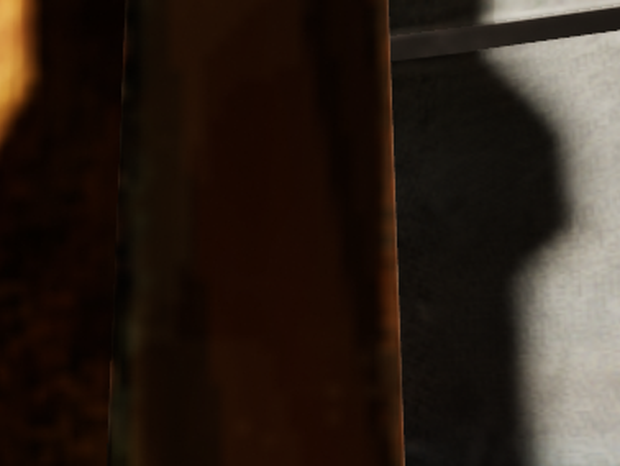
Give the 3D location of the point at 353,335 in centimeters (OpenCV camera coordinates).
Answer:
(0.3, 0.7, 9.6)

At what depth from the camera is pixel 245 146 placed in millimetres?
102

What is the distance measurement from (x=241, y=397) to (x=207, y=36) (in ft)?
0.092

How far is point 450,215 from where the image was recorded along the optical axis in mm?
233

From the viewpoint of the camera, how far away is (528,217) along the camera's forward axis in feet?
0.748

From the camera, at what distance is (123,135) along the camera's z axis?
0.339 ft

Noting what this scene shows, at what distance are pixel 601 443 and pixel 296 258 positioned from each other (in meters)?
0.123

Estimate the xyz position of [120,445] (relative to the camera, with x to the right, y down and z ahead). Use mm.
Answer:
(-13, 14, 94)

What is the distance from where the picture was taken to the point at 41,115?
0.245 metres

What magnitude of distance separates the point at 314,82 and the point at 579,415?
122 millimetres

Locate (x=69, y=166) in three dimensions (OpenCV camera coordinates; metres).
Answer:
(-0.041, -0.011, 0.239)

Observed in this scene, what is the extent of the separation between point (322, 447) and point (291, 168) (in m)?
0.021

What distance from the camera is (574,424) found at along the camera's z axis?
0.697 ft

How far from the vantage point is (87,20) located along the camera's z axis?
0.249 meters

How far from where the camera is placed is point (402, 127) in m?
0.243

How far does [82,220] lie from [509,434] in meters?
0.078

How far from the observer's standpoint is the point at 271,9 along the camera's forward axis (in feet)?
0.349
